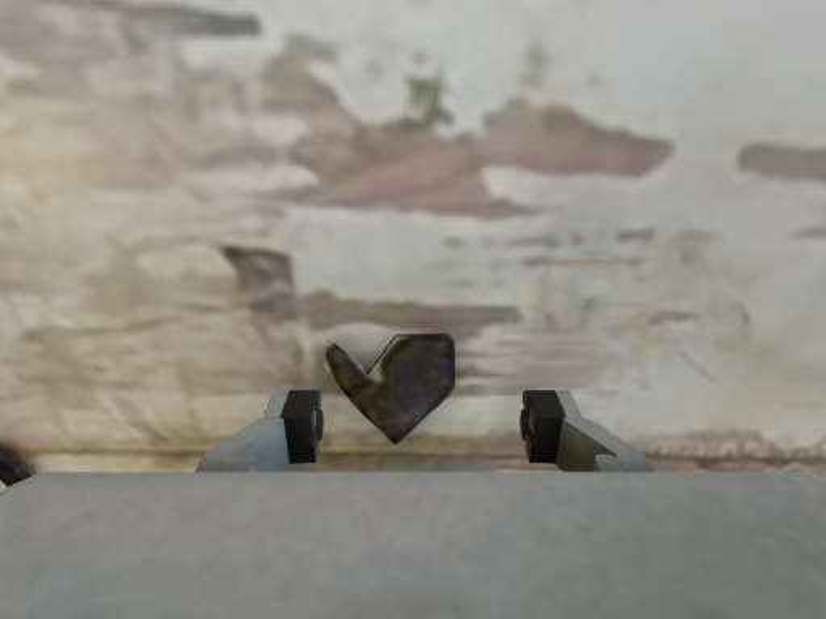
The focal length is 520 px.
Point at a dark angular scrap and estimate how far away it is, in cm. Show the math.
Pixel: (408, 371)
Endpoints: (342, 390), (454, 390)
Apparent span = 454 - 342 = 112 px
Real span ≈ 4.3 cm
Depth = focal length × real span / apparent span = 520 × 4.3 / 112 = 20.0 cm
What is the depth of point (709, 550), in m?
0.102
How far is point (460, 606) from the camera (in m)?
0.091
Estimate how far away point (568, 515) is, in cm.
10.9
